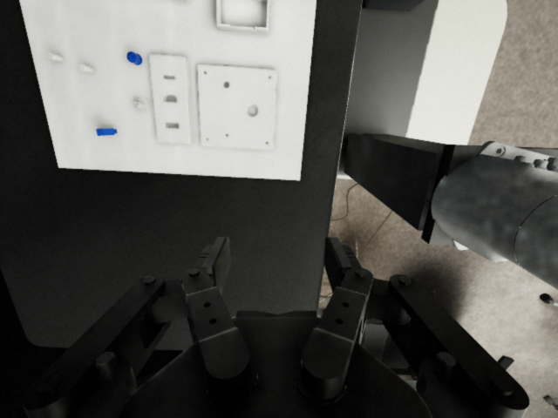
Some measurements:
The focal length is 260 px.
Question: which way to nudge the arm for the spot at [259, 151], left or right
Answer: Left

Question: What movement along the gripper's own three axes takes its tips to the spot at [179, 0]? Roughly is fine.
Answer: 13 centimetres to the left; 22 centimetres up; 26 centimetres forward

Question: Fingertips to the spot at [281, 227]: how far? Roughly is fine.
Answer: Around 29 centimetres

Question: Determine, in the wrist camera frame, whether the TCP must shift up or down to point straight at the spot at [259, 151].
Answer: Up

